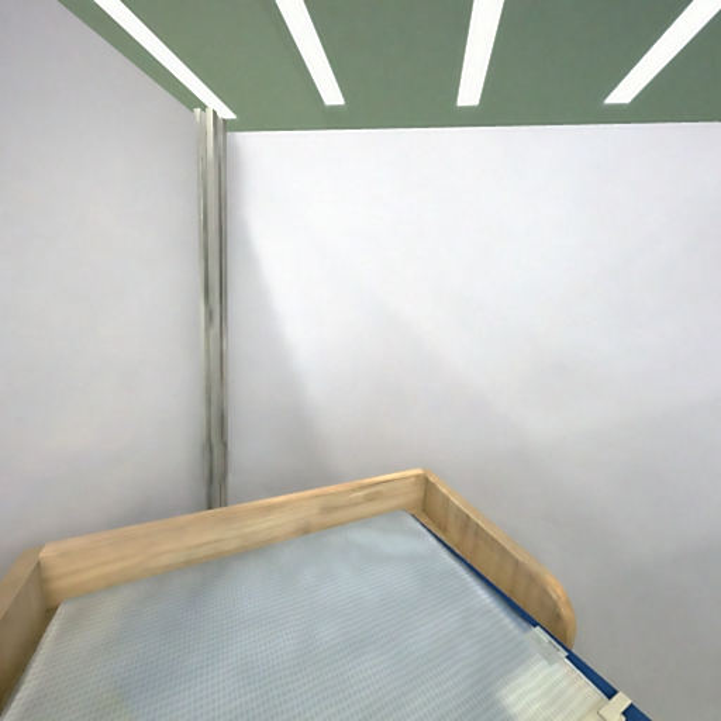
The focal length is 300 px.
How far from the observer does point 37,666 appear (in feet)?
0.649

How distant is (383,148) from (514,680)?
1.752ft

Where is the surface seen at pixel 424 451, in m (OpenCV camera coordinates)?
(0.097, 0.138, 0.462)

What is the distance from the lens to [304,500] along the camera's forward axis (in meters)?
0.326

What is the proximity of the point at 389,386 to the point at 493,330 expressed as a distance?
0.165m

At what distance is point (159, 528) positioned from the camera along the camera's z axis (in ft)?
0.886

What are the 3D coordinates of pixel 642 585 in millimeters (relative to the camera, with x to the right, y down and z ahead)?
(400, 318, 430)

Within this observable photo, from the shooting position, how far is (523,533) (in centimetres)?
45.3

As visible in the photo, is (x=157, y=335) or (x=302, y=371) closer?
(x=157, y=335)

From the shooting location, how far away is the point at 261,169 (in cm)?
44.0

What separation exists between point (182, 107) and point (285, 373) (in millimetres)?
370

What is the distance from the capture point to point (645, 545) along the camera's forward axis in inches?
16.56

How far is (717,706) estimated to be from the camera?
438mm

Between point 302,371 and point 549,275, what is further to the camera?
point 302,371

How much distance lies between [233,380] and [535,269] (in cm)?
47.9

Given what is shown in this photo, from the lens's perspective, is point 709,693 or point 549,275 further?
point 709,693

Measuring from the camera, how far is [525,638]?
22.4 centimetres
